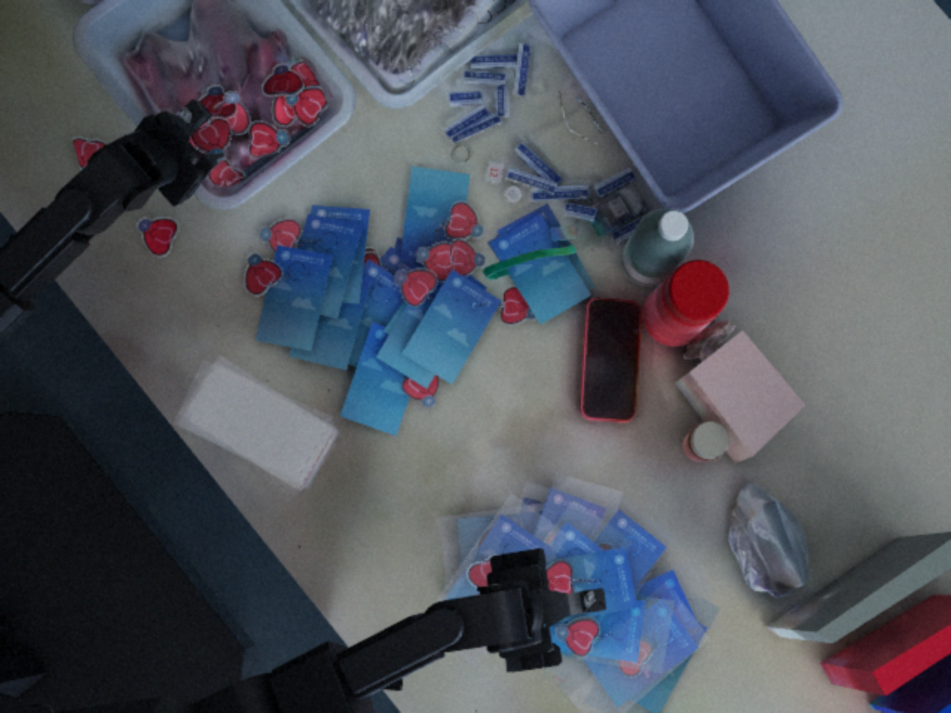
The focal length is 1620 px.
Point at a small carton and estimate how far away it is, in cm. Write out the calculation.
Location: (724, 394)
Edge pixels: (708, 357), (772, 437)
Span in pixels = √((772 − 708)² + (437 − 357)²) = 102 px
Physical span ≈ 13.0 cm
Depth = focal length × physical span ÷ span in pixels = 1620 × 13.0 ÷ 102 = 206.5 cm
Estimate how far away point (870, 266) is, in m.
2.221
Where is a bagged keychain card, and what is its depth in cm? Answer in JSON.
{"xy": [580, 526], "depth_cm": 211.9}
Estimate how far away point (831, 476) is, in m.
2.177
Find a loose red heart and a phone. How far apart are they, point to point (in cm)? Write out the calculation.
Loose red heart: at (167, 230), depth ≈ 217.9 cm
Phone: at (607, 323), depth ≈ 217.8 cm
Offset across the image ≈ 60.6 cm
Depth offset = 217.9 − 217.8 = 0.1 cm
Distance = √(offset across the image² + depth offset²) = √(60.6² + 0.1²) = 60.6 cm
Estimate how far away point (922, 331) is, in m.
2.212
